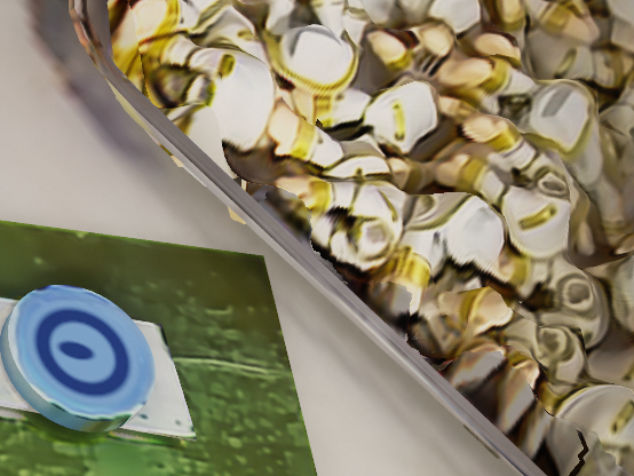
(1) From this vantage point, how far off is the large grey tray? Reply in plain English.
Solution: I'd estimate 453 mm.
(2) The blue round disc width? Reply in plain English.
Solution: Approximately 29 mm.
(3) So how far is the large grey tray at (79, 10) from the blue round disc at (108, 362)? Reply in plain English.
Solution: Roughly 76 mm in a straight line.
